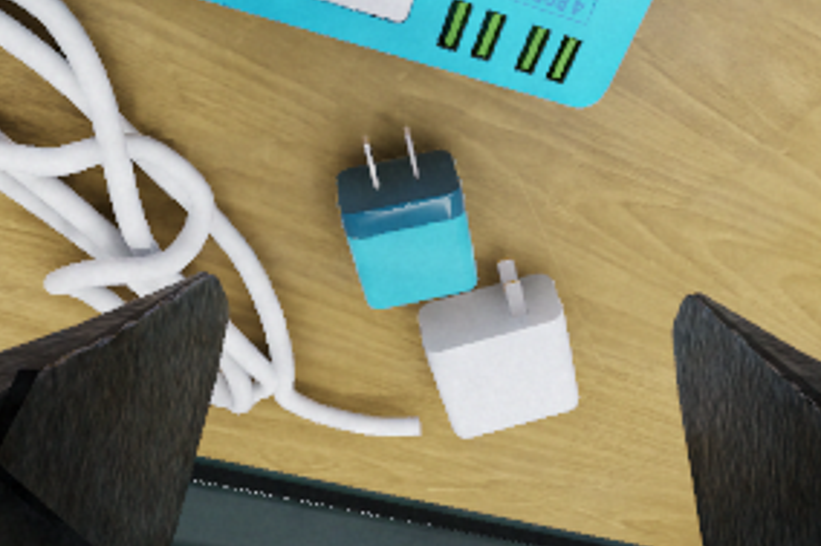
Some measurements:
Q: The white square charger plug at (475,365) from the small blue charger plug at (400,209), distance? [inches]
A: about 3.0 inches
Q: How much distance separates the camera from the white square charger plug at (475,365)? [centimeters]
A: about 29.9 centimeters
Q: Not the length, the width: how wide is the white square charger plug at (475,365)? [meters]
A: about 0.053 meters
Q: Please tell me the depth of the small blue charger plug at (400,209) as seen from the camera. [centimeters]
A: about 24.5 centimeters
